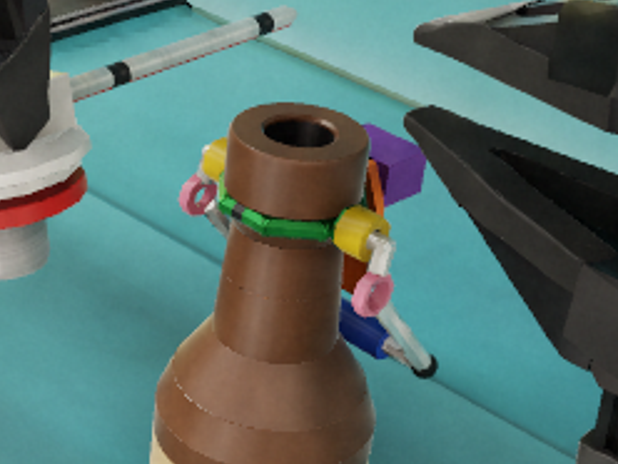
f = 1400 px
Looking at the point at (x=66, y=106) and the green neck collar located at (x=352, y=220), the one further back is the green neck collar located at (x=352, y=220).
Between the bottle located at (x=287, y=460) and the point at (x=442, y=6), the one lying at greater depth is the point at (x=442, y=6).
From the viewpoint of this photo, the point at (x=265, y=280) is 0.443 meters away.
